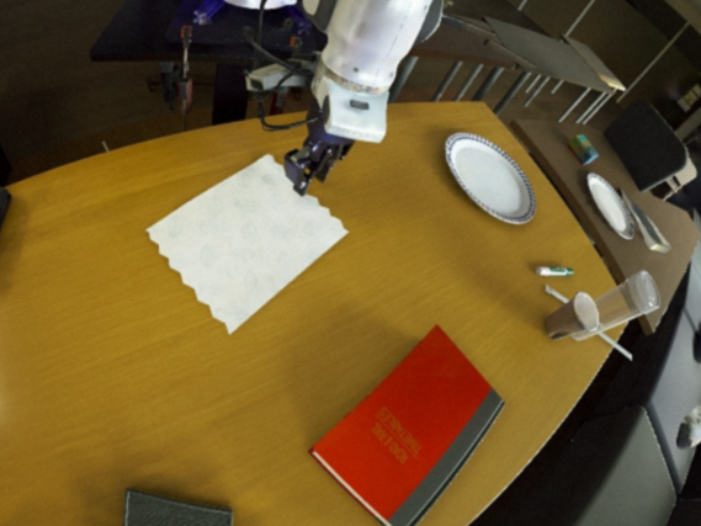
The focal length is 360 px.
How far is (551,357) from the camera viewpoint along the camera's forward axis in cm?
59.6

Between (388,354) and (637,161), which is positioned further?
(637,161)

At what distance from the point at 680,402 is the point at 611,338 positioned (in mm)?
1215

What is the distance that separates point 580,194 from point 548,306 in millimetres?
521

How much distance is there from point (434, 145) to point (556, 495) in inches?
48.64

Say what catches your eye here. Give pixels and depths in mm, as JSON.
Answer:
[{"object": "red book", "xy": [444, 413], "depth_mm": 423}, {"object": "multicoloured box", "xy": [584, 149], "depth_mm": 1036}, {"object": "white plate", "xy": [494, 187], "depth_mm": 766}, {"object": "brown cup", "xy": [561, 319], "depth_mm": 582}, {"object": "clear container", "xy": [626, 299], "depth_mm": 514}, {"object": "white napkin", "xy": [242, 214], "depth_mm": 514}]

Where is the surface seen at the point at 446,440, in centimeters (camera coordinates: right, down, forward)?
(12.1, 22.1, 40.5)

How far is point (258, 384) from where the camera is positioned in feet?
1.356

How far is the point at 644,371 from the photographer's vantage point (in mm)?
1287

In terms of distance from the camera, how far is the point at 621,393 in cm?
131.7

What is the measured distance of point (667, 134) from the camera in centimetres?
107.9

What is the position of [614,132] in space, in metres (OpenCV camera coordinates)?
(1.262, -0.623, 1.337)

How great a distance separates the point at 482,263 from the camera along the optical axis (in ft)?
2.103

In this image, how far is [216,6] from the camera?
606 millimetres

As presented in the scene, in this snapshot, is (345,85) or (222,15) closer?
(345,85)

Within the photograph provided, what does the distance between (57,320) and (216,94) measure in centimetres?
57.3

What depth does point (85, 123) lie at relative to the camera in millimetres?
1325
